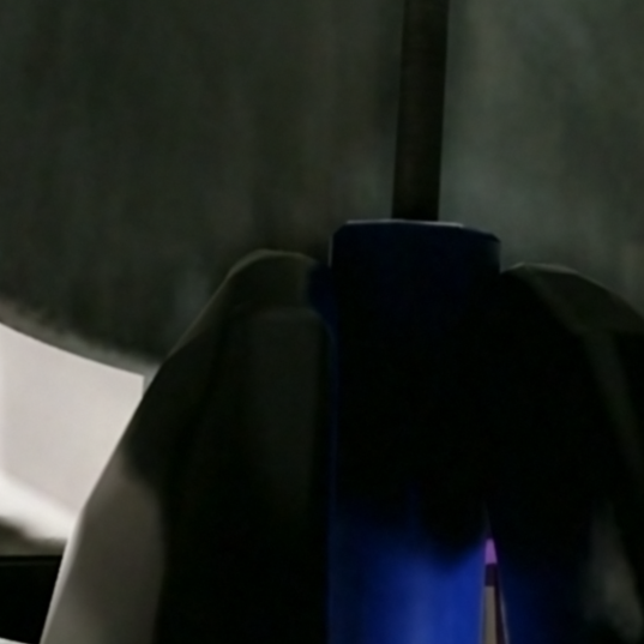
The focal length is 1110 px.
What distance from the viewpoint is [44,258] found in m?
0.102

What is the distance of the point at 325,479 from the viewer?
0.065 m

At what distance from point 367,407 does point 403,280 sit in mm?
11

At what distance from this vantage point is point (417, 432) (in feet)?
0.314

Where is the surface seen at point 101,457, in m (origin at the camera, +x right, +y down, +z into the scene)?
(-0.040, 0.025, 0.204)

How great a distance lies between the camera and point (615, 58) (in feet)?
0.416

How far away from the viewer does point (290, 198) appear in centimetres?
12.6

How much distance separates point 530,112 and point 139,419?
0.073m

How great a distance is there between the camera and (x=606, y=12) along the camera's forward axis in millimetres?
129

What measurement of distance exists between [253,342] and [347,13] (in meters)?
0.075

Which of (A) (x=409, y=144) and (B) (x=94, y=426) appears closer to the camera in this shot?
(A) (x=409, y=144)

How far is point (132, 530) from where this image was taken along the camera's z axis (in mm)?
63

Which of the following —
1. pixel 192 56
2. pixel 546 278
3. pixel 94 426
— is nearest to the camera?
pixel 546 278

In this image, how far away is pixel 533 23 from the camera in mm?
134

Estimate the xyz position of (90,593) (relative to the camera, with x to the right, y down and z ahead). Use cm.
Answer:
(-1.3, 1.5, 6.1)

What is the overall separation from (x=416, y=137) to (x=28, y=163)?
0.117 ft

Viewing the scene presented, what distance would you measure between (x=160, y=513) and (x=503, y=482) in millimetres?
37

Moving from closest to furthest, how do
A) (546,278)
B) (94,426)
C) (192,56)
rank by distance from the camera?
(546,278), (192,56), (94,426)

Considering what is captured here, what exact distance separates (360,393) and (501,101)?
1.99 inches

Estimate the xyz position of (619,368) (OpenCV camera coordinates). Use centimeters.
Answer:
(2.0, 0.3, 7.4)

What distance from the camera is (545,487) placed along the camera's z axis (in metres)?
0.079

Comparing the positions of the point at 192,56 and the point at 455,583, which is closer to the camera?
the point at 455,583

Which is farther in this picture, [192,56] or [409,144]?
[192,56]
